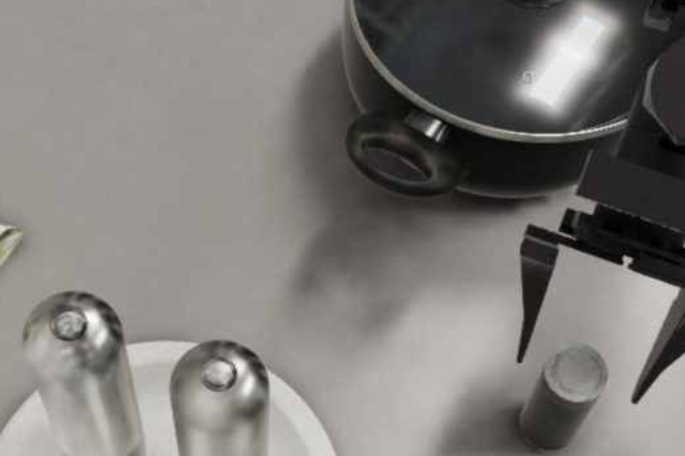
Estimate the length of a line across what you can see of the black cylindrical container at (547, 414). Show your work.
Actual span ≈ 4.0 cm
Edges: (525, 403), (578, 430)
Span in the image = √((578 - 525)² + (430 - 403)²) = 59 px
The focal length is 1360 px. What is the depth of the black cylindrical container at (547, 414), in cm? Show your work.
Distance = focal length × actual span / span in the image = 1360 × 4.0 / 59 = 92.2 cm
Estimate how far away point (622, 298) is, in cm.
97.8
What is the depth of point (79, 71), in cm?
101.1
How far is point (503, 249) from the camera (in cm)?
98.5
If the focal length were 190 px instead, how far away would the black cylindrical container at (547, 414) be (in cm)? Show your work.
Distance = focal length × actual span / span in the image = 190 × 4.0 / 59 = 12.9 cm
